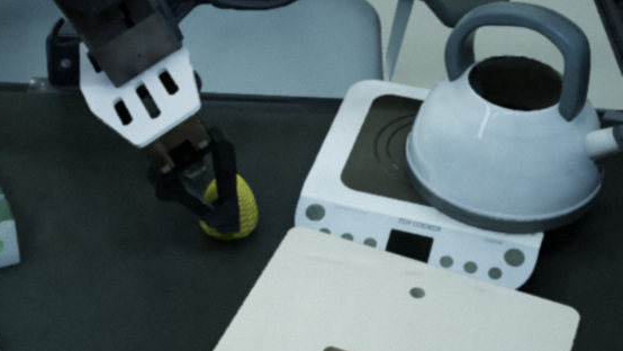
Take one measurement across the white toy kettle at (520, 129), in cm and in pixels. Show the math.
Real size ≈ 13.7 cm
Edge pixels: (479, 228), (567, 18)
Size in pixels = √((567 − 479)² + (228 − 18)²) = 228 px
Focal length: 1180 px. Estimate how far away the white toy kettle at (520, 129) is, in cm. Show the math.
Depth = focal length × real size ÷ size in pixels = 1180 × 13.7 ÷ 228 = 70.9 cm
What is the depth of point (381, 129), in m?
0.804
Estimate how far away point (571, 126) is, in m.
0.710
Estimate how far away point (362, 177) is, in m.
0.763
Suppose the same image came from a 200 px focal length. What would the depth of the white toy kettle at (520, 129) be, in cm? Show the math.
Depth = focal length × real size ÷ size in pixels = 200 × 13.7 ÷ 228 = 12.0 cm
